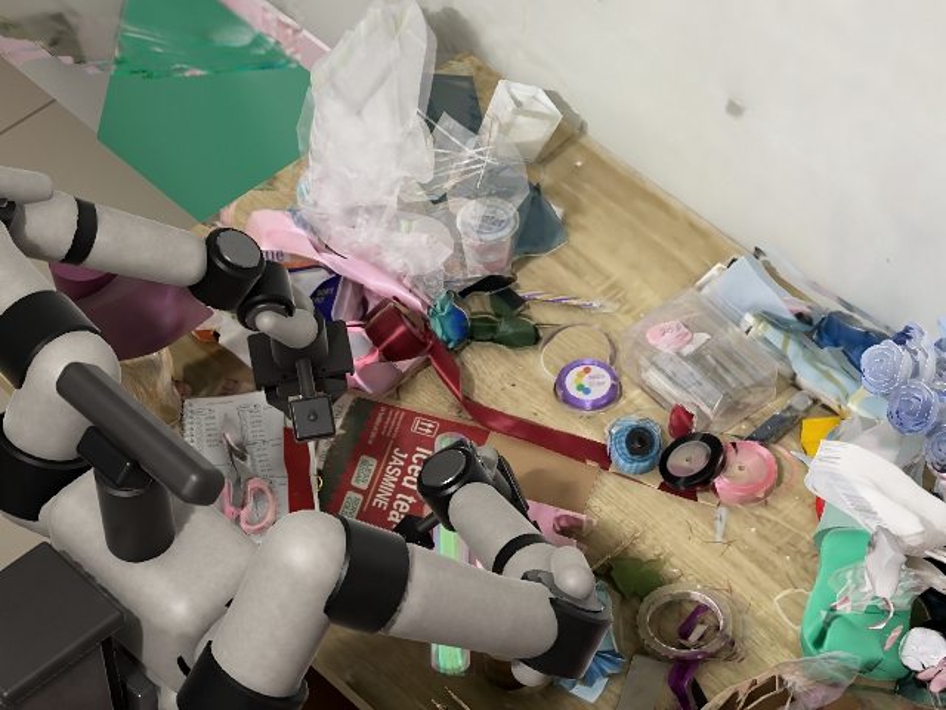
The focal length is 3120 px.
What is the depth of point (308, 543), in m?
2.528
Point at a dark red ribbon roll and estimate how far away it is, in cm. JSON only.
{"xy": [390, 336], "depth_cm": 335.5}
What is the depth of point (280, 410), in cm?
319.7
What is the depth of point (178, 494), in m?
2.513
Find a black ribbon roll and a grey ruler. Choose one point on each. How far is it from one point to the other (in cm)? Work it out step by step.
Black ribbon roll: at (689, 469), depth ≈ 327.3 cm
Grey ruler: at (645, 681), depth ≈ 312.4 cm
Offset across the image ≈ 21.3 cm
Depth offset = 327.3 − 312.4 = 14.9 cm
Distance = √(offset across the image² + depth offset²) = √(21.3² + 14.9²) = 26.0 cm
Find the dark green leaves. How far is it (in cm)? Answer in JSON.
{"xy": [492, 330], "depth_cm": 342.8}
